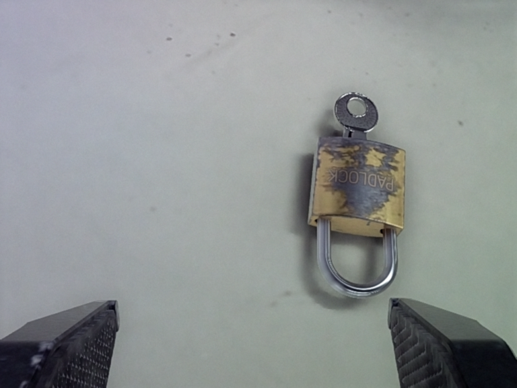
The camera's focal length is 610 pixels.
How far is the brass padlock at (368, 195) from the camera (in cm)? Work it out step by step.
Real span ≈ 2.5 cm
Opposite edges: (311, 190), (404, 199)
Span in the image = √((404 − 311)² + (199 − 190)²) = 93 px
Depth = focal length × real span / span in the image = 610 × 2.5 / 93 = 16.4 cm
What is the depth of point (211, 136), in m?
0.17
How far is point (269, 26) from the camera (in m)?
0.19
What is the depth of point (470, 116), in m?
0.19
